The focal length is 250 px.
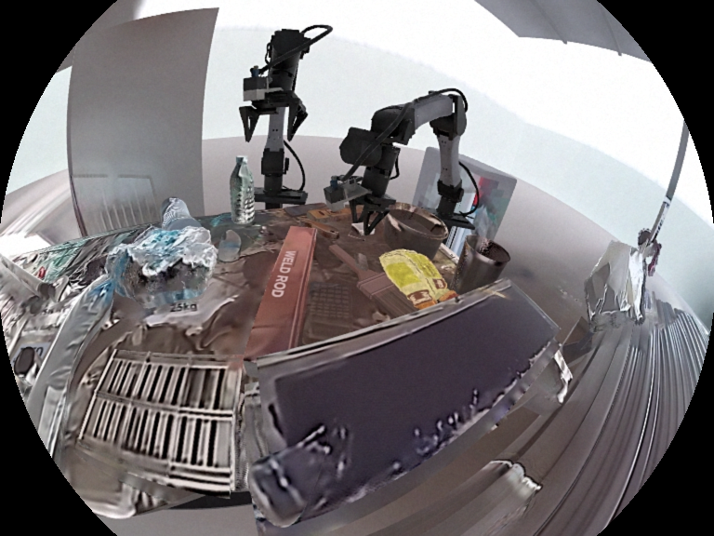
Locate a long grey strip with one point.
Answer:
(99, 290)

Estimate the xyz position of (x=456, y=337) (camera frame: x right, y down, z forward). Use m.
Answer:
(0.132, 0.092, 0.301)

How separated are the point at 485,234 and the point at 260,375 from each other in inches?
73.19

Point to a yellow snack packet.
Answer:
(410, 280)

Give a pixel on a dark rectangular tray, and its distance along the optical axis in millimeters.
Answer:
(408, 410), 210 millimeters

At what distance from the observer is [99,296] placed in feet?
0.908

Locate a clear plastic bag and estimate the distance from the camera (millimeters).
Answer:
(152, 270), 315 millimeters

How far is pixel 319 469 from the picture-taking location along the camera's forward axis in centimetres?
15.0

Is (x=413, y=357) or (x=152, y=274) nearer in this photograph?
(x=413, y=357)

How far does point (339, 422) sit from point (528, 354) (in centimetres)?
28.9

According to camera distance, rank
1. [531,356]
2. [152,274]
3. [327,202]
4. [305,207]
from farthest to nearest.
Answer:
[305,207]
[327,202]
[152,274]
[531,356]

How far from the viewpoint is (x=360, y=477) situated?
15.1 centimetres

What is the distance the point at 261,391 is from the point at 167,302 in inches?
11.99

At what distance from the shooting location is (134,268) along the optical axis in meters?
0.300

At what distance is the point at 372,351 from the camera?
0.269 metres

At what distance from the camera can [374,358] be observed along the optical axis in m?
0.260

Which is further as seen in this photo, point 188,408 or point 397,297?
point 397,297

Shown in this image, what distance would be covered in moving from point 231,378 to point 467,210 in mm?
1606

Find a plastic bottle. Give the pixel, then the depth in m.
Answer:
[245,187], 0.556 m

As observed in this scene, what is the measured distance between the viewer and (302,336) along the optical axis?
347 millimetres

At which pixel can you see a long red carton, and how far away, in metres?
(280, 299), 0.360 metres

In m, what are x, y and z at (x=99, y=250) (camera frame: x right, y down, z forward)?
(-0.707, -0.047, 0.416)

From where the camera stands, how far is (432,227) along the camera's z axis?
2.196ft
